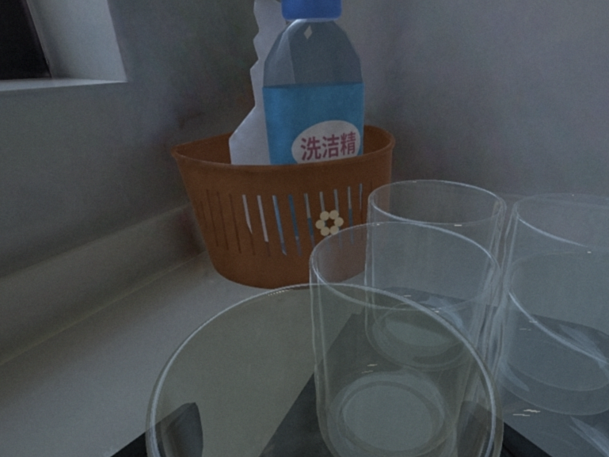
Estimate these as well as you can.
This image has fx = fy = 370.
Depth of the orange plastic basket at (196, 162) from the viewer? Measured from the camera, the orange plastic basket at (196, 162) is 10.9 in away.
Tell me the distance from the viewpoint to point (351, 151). Point (351, 151) has a depth from the camera of 11.8 in.
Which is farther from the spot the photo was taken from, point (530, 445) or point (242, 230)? Given point (530, 445) and point (242, 230), the farther one from the lens is point (242, 230).
